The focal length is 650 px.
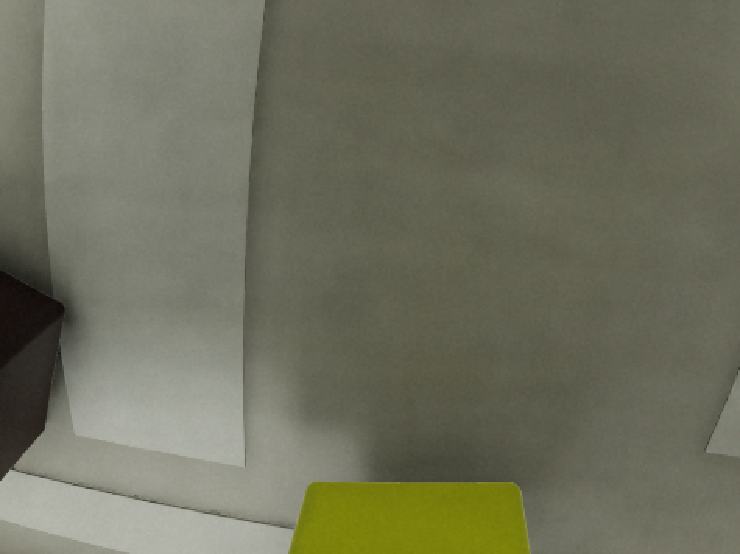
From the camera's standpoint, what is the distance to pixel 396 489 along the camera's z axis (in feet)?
0.326

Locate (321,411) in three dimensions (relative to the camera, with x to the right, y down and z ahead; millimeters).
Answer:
(-10, 26, 126)

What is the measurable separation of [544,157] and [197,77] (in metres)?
0.059

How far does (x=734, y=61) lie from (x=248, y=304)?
9.5 cm

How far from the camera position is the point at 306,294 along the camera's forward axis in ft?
0.384

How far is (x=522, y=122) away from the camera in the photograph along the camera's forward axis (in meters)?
0.101

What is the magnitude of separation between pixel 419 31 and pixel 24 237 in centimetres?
8.5

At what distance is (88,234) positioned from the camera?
117mm

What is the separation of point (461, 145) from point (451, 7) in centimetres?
2.3

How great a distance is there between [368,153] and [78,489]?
107 millimetres

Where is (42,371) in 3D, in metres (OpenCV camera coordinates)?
(-0.067, 0.017, 0.120)

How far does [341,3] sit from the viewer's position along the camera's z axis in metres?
0.098

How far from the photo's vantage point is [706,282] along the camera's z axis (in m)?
0.106

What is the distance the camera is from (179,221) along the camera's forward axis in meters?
0.114

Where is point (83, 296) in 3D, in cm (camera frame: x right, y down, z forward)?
(-5.8, 0.2, 12.2)

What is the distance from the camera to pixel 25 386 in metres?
0.114

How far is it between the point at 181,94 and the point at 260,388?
58mm

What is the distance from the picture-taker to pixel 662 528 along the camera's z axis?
12.7 centimetres
